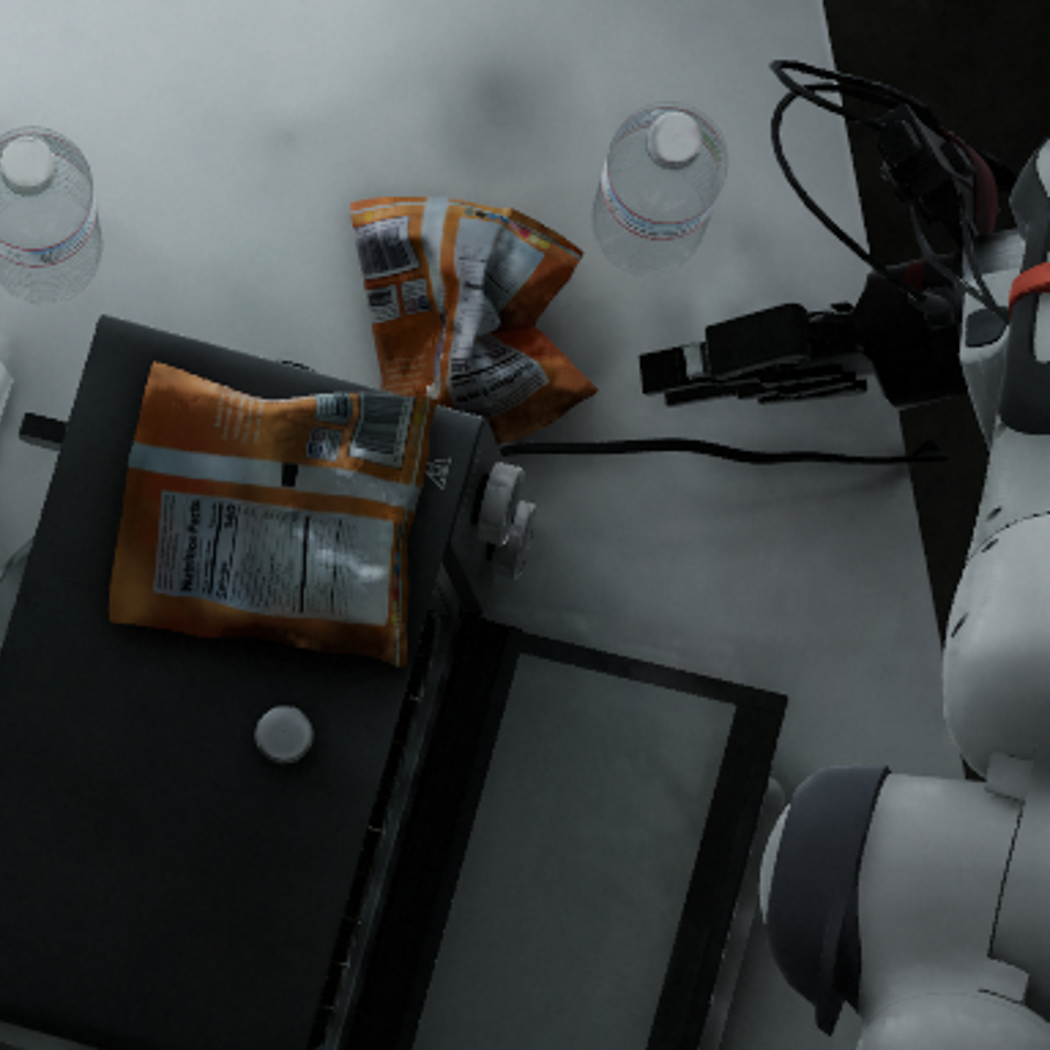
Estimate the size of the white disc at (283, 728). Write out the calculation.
True size ≈ 2.9 cm
Edges: (283, 705), (283, 762)
Apparent size = 762 - 705 = 57 px
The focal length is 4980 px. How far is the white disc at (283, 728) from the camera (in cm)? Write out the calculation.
Depth = focal length · true size / apparent size = 4980 · 2.9 / 57 = 253.4 cm
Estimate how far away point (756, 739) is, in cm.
262.6
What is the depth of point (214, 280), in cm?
272.6
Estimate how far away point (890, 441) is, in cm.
271.5
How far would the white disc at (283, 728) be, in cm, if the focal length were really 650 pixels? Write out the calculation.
Depth = focal length · true size / apparent size = 650 · 2.9 / 57 = 33.1 cm
